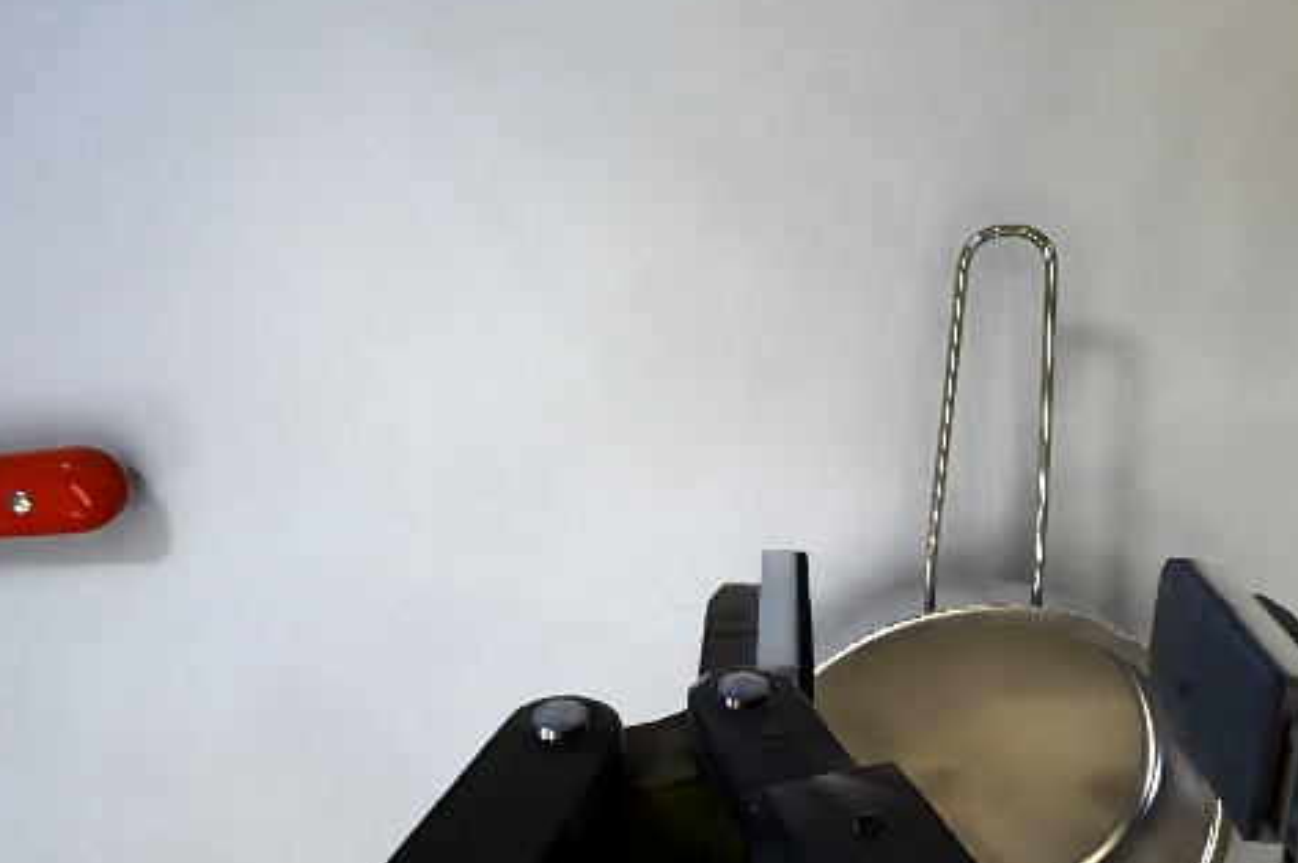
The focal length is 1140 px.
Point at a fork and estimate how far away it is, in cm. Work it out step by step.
Location: (94, 485)
Opposite edges: (3, 451), (8, 538)
Apparent span = √((8 − 3)² + (538 − 451)²) = 87 px
Real span ≈ 1.8 cm
Distance = focal length × real span ÷ apparent span = 1140 × 1.8 ÷ 87 = 23.6 cm
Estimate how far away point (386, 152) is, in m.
0.21
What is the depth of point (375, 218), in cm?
21.7
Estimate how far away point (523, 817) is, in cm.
9.9
